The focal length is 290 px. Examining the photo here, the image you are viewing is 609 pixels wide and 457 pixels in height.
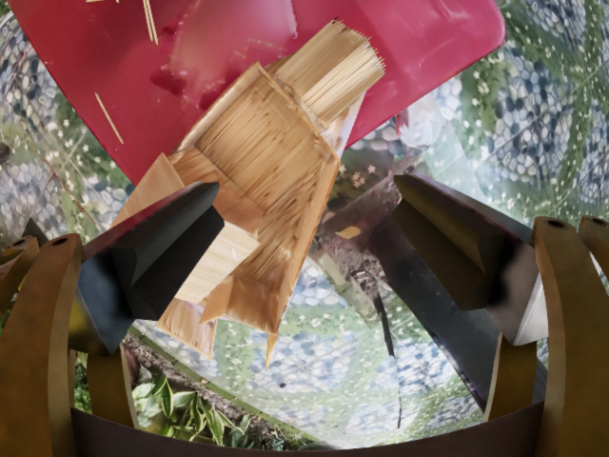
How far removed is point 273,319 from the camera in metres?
0.259

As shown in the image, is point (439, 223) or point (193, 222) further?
point (193, 222)

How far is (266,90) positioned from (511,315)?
22.8 cm

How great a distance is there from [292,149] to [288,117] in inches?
1.12

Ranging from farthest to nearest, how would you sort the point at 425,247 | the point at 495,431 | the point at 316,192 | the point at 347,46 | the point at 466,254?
1. the point at 316,192
2. the point at 347,46
3. the point at 425,247
4. the point at 466,254
5. the point at 495,431

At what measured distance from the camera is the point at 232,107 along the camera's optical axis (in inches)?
8.69

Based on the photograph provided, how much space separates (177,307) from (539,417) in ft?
1.001

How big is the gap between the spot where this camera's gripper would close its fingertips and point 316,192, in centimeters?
12.7

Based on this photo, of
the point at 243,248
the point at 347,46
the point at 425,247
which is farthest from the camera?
the point at 243,248

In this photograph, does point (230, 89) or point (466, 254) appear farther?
point (230, 89)

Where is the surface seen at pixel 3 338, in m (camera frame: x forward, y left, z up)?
(0.017, 0.034, -0.012)

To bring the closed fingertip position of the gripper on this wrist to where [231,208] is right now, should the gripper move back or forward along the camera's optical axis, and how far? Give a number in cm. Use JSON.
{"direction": "forward", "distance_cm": 8.1}

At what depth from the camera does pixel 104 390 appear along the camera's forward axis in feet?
0.134

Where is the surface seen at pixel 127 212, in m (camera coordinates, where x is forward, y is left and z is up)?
(0.182, 0.130, 0.012)

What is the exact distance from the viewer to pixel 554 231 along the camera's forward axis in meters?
0.038

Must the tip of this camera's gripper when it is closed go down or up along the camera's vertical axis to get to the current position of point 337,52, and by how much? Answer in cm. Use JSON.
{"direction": "up", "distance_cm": 10.1}

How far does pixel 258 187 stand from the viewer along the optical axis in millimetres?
253

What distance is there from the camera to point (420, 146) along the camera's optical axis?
25.96 inches

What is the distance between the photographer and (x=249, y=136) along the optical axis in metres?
0.233

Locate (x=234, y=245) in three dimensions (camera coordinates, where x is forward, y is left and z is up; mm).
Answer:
(194, 49, -12)

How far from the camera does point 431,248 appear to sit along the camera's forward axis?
0.082 meters

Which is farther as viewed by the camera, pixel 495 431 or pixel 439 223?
pixel 439 223

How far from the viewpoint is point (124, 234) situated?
61 mm

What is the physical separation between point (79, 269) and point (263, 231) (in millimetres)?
232

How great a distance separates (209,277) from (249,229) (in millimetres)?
47

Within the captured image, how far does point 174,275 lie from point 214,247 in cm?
11.4

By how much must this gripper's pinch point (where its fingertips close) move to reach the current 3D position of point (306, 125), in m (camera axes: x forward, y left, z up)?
(0.103, -0.001, 0.072)
